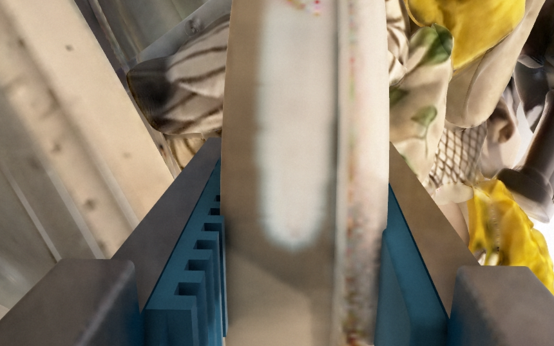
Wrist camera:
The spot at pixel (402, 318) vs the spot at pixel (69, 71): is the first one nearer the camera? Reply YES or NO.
YES

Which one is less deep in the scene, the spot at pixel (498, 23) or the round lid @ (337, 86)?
the round lid @ (337, 86)

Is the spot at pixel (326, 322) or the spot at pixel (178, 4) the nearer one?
the spot at pixel (326, 322)

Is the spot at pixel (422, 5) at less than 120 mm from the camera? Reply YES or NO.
NO

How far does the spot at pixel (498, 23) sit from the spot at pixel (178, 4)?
200 mm

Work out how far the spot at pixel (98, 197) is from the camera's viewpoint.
233 mm

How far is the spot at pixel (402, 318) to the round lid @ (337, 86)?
28 mm

